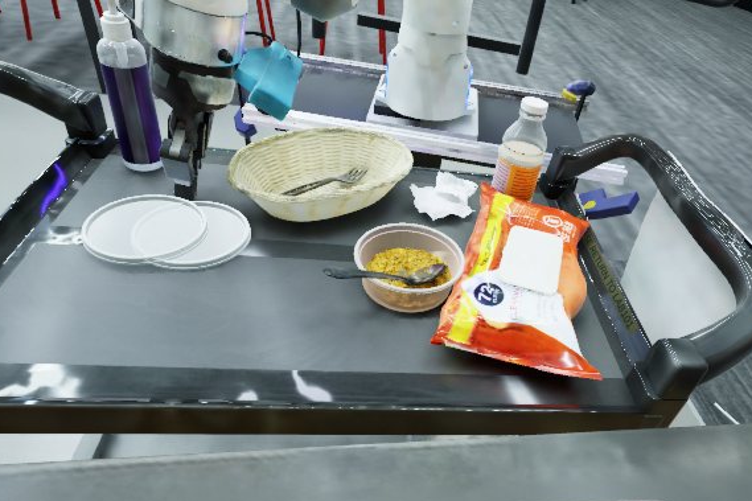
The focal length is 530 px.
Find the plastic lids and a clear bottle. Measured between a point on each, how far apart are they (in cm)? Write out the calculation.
Plastic lids: pixel (153, 242), depth ≈ 55.2 cm
Clear bottle: pixel (514, 163), depth ≈ 68.8 cm
Difference in the image plane ≈ 41.1 cm
Depth difference = 68.8 - 55.2 = 13.6 cm
Straight-line distance = sqrt(difference in the image plane^2 + depth difference^2) = sqrt(41.1^2 + 13.6^2) = 43.3 cm
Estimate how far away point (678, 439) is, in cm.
43.5
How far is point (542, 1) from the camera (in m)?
1.227
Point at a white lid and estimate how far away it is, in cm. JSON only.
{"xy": [234, 231], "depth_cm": 59.8}
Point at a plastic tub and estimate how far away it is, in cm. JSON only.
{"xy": [443, 243], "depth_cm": 59.6}
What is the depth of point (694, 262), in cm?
63.5
